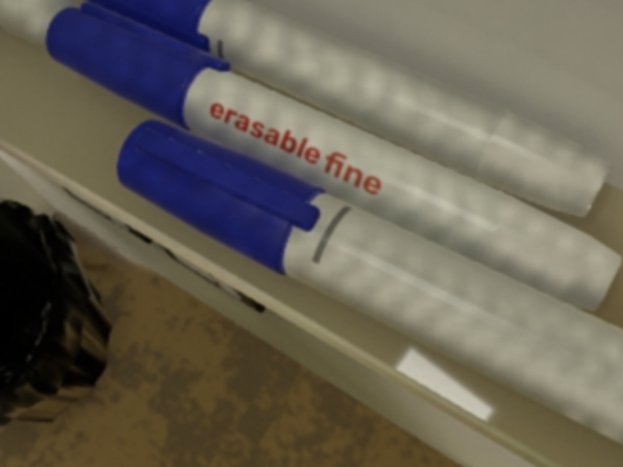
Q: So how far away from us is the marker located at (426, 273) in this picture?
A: The estimated depth of the marker located at (426, 273) from the camera is 132 mm.
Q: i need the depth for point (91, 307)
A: Point (91, 307) is at a depth of 910 mm.
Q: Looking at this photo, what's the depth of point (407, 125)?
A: In camera coordinates, point (407, 125) has a depth of 154 mm.
